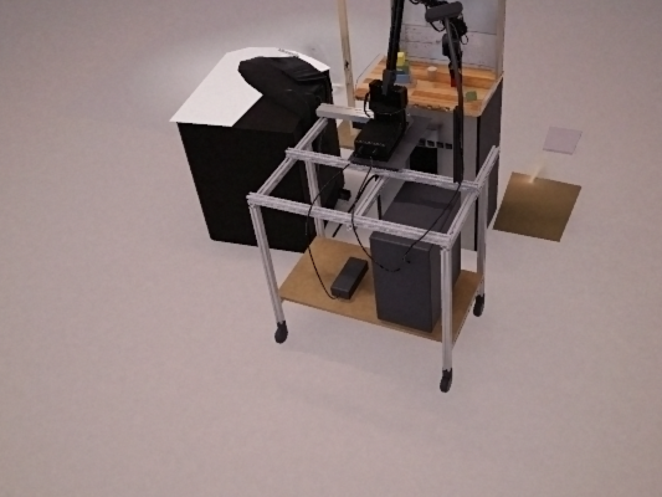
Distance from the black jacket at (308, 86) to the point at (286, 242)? ~53 cm
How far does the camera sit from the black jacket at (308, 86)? ~234 cm
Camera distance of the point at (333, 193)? ~267 cm
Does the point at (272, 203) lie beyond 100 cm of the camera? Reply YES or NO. YES
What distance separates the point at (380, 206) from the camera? ~250 cm
